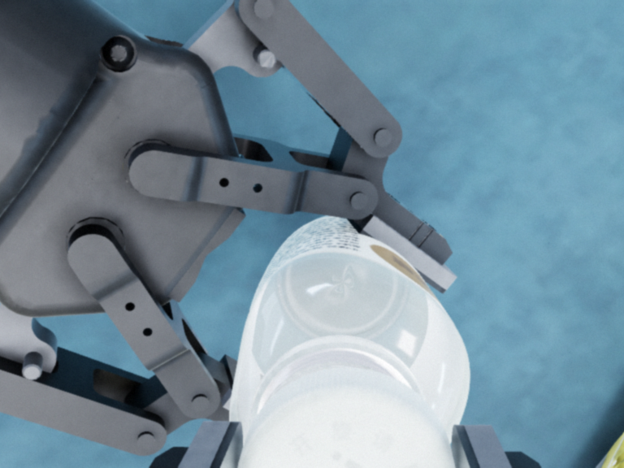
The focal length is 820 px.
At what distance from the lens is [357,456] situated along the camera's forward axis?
14.4cm

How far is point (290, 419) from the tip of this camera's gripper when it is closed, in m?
0.02

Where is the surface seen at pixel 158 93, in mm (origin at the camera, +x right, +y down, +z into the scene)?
(-38, -35, 208)

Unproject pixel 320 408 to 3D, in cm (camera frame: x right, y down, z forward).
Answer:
(0.2, 3.0, 14.3)

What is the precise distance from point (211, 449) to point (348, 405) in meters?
0.02

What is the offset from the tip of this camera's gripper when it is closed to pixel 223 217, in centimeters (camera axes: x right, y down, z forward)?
(-3.0, -5.0, 7.6)

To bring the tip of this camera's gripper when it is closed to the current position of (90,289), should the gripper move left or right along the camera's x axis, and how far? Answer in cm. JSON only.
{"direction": "left", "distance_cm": 6.3}

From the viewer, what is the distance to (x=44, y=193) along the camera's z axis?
21.0cm

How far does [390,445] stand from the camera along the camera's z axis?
5.63 inches

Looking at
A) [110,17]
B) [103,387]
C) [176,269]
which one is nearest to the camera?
[110,17]

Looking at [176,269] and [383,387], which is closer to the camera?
[383,387]

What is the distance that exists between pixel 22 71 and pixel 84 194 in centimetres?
4.2

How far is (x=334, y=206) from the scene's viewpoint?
0.752 feet

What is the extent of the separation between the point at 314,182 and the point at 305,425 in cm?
9.5

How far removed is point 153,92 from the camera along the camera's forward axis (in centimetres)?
20.7

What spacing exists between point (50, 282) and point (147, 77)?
60mm

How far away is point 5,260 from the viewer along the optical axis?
0.21m

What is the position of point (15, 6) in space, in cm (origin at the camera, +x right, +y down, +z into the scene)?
(-6.4, -4.9, 18.1)

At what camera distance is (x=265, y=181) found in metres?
0.22

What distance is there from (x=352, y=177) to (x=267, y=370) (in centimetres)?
6.9

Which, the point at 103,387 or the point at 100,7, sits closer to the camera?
the point at 100,7

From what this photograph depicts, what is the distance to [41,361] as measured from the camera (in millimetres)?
230

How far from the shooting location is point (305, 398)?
0.14 meters

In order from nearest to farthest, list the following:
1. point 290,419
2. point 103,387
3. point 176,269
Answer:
point 290,419, point 176,269, point 103,387
